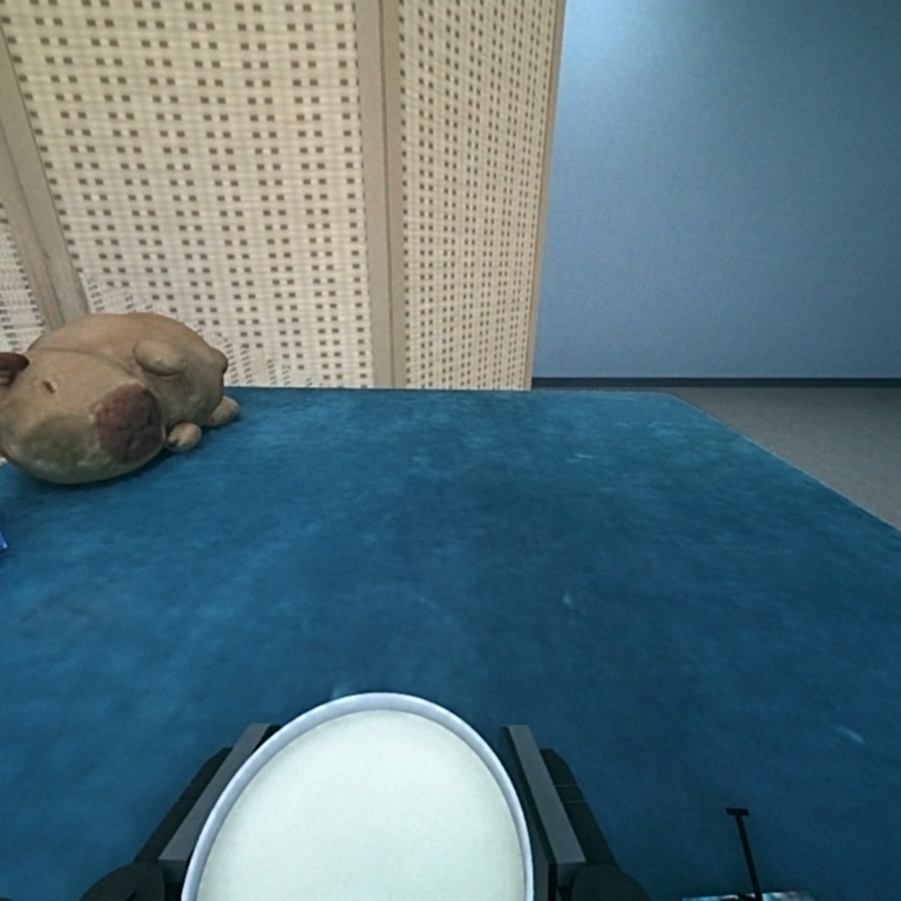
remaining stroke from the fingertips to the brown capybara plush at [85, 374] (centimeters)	21.8
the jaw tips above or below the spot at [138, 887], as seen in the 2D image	above
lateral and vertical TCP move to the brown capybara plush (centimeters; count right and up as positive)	(-24.0, +12.0)
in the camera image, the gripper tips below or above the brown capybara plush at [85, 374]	below
